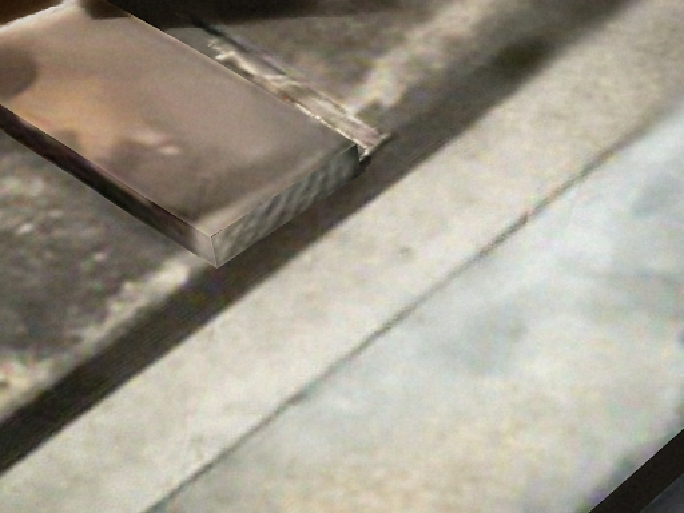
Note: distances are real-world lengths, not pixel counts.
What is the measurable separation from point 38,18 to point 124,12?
0.102 feet

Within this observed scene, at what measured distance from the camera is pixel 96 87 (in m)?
0.76

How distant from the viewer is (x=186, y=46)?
2.535 feet

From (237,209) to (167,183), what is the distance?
26 millimetres

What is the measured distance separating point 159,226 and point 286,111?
0.200ft

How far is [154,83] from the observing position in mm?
759

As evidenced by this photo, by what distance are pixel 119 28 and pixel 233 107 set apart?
0.197ft

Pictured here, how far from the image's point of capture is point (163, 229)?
2.379 ft

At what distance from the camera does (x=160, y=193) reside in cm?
72.2

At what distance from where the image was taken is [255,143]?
2.418ft

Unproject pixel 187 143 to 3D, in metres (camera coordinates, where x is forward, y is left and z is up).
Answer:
(0.738, 0.052, 0.038)

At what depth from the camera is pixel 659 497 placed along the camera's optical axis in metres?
0.65

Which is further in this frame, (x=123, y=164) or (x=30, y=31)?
(x=30, y=31)

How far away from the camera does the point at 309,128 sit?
74.1cm

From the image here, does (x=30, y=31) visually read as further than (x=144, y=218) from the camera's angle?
Yes

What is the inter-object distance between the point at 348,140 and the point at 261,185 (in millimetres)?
35

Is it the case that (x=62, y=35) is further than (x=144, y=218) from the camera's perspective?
Yes

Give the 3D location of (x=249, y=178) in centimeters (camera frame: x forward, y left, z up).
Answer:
(72.5, 3.1, 2.6)

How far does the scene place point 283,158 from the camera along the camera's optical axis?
73.2cm

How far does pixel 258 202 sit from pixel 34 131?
87 millimetres

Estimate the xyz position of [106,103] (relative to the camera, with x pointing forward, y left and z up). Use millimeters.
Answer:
(753, 81, 52)
